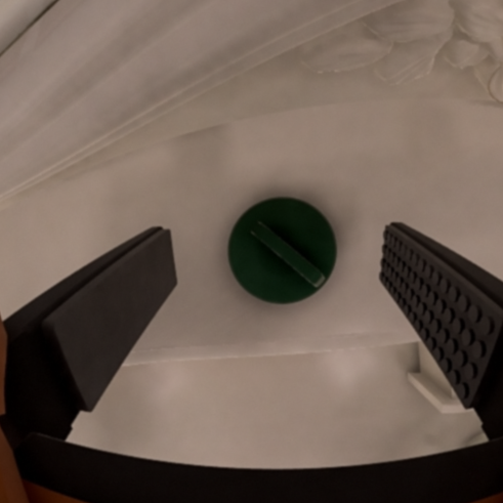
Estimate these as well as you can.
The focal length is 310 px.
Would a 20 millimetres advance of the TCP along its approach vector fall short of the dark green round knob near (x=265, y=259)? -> Yes.
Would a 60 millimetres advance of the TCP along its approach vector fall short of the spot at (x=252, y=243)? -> No.
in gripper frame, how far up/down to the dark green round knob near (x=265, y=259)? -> 17 millimetres down.
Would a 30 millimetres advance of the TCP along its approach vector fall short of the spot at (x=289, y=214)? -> Yes.
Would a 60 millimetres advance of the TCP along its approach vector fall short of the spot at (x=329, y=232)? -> No.
